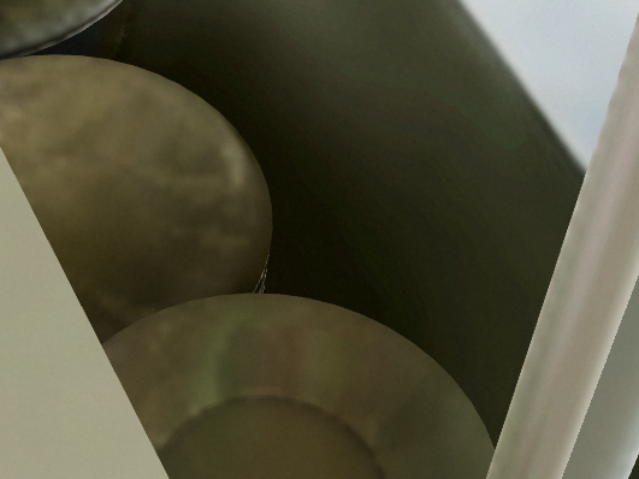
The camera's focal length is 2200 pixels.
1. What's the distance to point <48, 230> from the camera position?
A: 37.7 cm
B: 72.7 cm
B
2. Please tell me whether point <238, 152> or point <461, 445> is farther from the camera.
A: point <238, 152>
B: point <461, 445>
A
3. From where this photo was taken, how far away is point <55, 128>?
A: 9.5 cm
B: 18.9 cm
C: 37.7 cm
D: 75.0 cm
D
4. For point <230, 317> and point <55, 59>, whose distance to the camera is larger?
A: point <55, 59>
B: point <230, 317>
A
